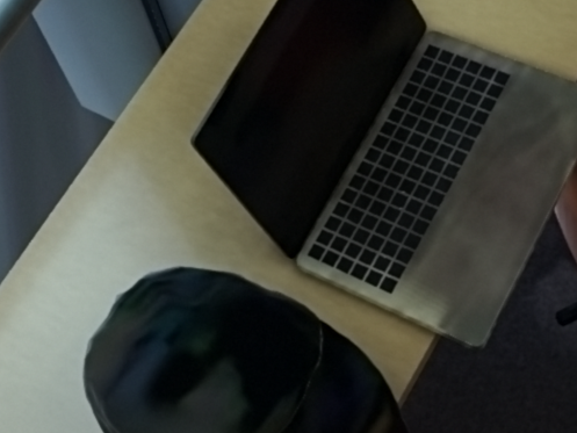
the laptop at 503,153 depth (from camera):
1.4 m.
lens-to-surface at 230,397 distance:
1.1 m.
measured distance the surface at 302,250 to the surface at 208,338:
0.2 m.
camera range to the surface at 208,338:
1.2 m.
